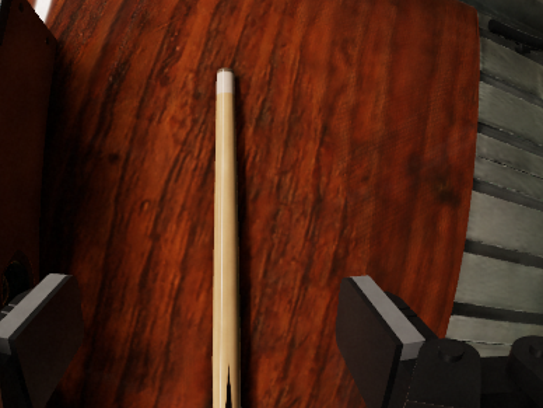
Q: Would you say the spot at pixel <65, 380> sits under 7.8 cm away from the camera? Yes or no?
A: no
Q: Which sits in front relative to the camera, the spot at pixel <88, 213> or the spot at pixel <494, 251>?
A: spot at pixel <88, 213>
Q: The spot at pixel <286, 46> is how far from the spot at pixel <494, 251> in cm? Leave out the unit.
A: 20.0
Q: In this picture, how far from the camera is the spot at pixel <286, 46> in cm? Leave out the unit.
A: 22.7
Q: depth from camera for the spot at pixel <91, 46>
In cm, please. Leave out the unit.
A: 21.2
